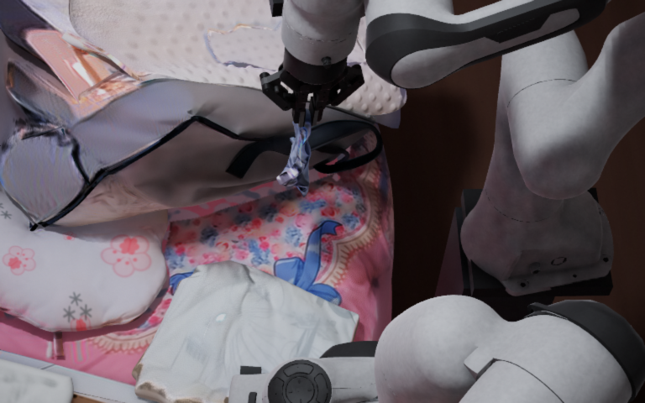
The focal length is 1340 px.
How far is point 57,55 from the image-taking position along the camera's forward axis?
1807 mm

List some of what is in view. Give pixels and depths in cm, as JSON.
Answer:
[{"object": "light blue cloth", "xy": [300, 155], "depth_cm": 173.5}]

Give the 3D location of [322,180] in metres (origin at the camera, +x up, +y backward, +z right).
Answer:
(0.033, -2.032, -0.001)

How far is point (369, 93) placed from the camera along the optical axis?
6.294 ft

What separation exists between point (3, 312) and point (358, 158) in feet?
1.832

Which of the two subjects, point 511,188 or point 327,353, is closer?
point 327,353

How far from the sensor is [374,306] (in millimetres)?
2000

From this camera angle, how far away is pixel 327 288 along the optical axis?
1.944m

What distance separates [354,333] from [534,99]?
0.462 metres

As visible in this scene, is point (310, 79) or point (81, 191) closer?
point (310, 79)

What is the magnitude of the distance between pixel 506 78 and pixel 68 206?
62.9cm

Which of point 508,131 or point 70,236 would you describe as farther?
point 70,236

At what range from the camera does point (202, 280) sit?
6.243ft

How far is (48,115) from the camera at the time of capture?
1817mm

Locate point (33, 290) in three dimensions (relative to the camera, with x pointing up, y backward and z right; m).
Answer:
(-0.123, -1.856, -0.401)

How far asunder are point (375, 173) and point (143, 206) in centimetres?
38.7

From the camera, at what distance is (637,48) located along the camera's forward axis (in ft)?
5.170

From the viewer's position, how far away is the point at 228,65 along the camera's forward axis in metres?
1.824
